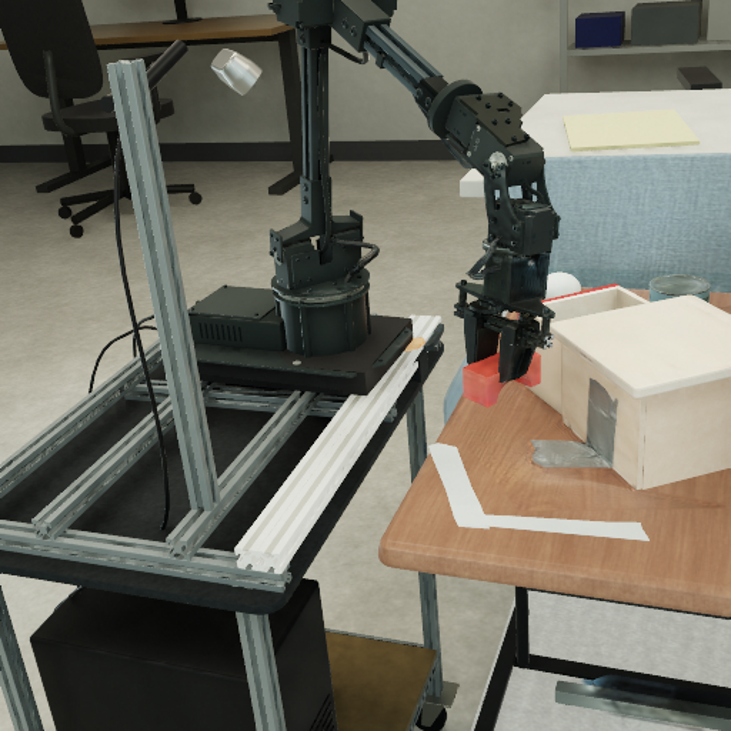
farther from camera: the wooden drawer box seen at column 648, row 347 than pixel column 717, row 143? Reply YES or NO. Answer: NO.
What's the straight distance from the grey tape seen at column 593, row 453 over to the wooden drawer box seen at column 648, row 347 in m? Answer: 0.11 m.
How far does the camera sit from the grey tape seen at column 593, row 453 in m? Answer: 0.85 m.
Not the pixel distance, the real one: how far is pixel column 576, row 591 from pixel column 717, row 143 in m? Answer: 1.13 m.
Need depth of pixel column 417, row 668 from the camera. Give it in m. Answer: 1.33 m.
